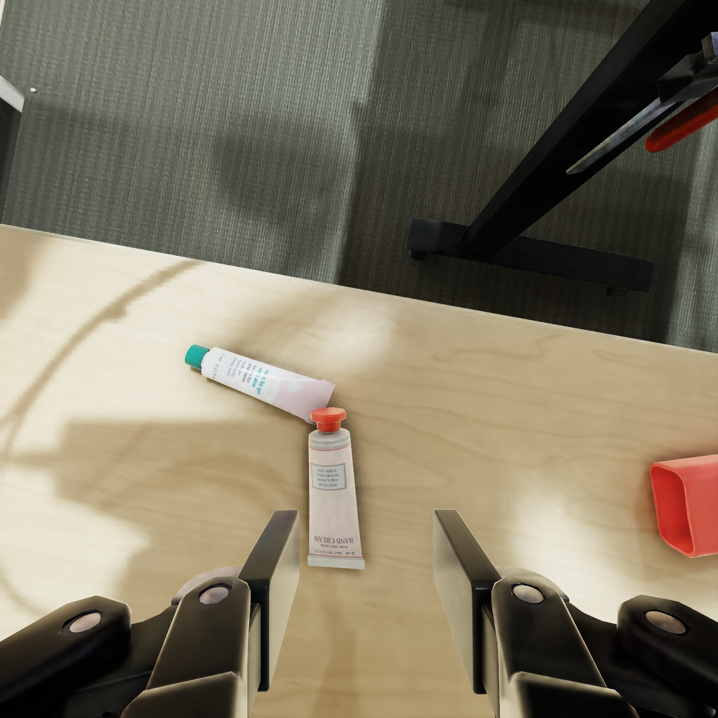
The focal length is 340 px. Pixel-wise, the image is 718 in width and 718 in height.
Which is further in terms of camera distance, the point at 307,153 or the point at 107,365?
the point at 307,153

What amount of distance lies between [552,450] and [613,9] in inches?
56.00

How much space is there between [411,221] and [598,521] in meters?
0.819

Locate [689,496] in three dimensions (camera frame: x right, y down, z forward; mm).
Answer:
(151, 63, 155)

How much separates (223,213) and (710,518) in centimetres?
106.7

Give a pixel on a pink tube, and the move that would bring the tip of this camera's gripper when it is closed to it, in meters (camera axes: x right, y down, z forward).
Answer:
(337, 552), offset (-0.013, 0.040, 0.064)

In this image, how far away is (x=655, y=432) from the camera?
0.576ft

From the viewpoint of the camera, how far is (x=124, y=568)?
0.175 metres

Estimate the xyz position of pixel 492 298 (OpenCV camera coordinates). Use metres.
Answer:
(0.371, -0.167, 0.939)

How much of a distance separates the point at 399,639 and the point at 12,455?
222 millimetres

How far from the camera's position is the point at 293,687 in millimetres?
174

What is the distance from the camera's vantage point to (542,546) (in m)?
0.175

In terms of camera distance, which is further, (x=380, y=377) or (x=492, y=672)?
(x=380, y=377)

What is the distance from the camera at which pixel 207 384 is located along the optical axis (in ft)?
0.578

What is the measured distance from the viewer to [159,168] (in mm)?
945

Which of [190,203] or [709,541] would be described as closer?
[709,541]

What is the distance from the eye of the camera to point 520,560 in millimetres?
175

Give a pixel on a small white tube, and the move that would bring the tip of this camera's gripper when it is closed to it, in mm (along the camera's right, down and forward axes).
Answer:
(287,395), offset (-38, -38, 64)

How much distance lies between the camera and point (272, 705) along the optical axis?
174 millimetres
